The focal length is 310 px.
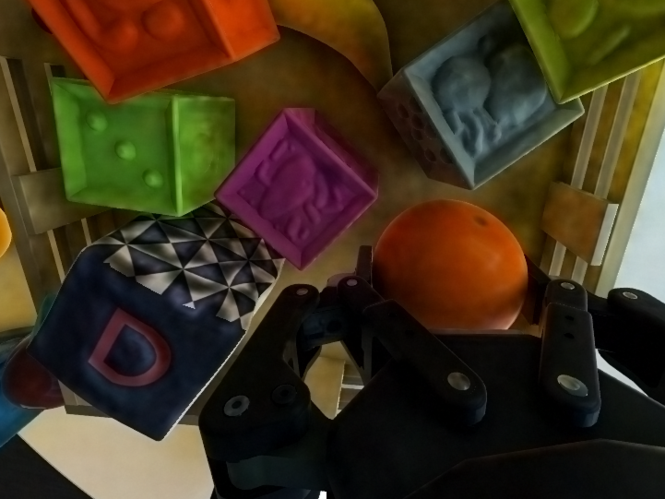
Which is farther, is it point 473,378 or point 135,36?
point 135,36

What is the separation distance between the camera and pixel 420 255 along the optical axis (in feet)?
0.394

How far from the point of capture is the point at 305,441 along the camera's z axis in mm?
79

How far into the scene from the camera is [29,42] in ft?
0.522

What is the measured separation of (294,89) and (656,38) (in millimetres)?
152

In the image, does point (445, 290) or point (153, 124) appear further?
point (153, 124)

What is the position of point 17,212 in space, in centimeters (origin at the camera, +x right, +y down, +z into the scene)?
(-15.1, -2.2, 17.3)

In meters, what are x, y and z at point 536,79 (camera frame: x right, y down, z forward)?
(0.079, -0.065, 0.100)

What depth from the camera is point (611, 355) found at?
10.7cm

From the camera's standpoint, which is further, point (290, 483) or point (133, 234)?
point (133, 234)

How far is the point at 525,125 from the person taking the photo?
109 mm

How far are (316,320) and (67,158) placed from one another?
0.439 ft

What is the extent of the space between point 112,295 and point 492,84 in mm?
173

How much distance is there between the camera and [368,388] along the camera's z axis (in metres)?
0.083

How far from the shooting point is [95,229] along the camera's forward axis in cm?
21.8

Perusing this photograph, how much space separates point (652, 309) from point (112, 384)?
219 millimetres

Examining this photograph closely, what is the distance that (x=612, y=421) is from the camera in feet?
0.216
